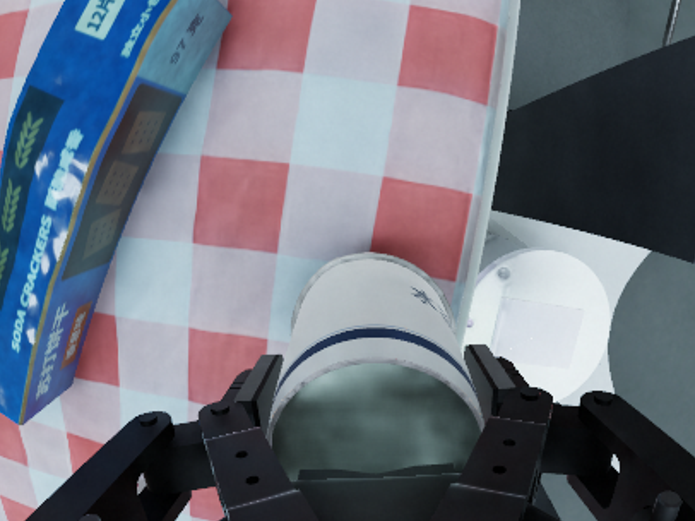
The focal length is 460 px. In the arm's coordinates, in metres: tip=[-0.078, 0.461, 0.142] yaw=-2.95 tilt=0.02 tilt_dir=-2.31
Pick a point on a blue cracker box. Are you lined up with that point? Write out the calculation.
Blue cracker box: at (83, 127)
Where the gripper would land: (371, 326)
Gap right in the picture ≈ -0.100 m
Gap up in the picture ≈ 0.097 m
Picture right, in the arm's axes = (cos(yaw), sin(yaw)) = (cos(-2.95), sin(-2.95)) = (-0.982, -0.190)
Picture up, in the arm's axes = (-sin(yaw), cos(yaw)) = (0.190, -0.982)
Move = gap right × picture right + gap up × picture up = -0.100 × (-0.982, -0.190) + 0.097 × (0.190, -0.982) = (0.117, -0.076) m
Target = tip + move = (-0.078, 0.461) + (0.117, -0.076) = (0.039, 0.385) m
Distance to move = √(0.117² + (-0.076)²) = 0.140 m
Lined up (within 0.02 m)? 0.140 ≥ 0.02, so no
